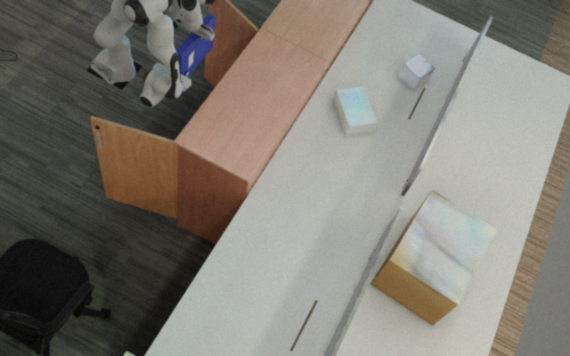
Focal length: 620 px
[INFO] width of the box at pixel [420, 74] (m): 0.2
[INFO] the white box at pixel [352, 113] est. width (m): 0.2
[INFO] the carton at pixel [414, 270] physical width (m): 0.4
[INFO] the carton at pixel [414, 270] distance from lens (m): 2.6
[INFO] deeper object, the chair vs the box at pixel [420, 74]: box
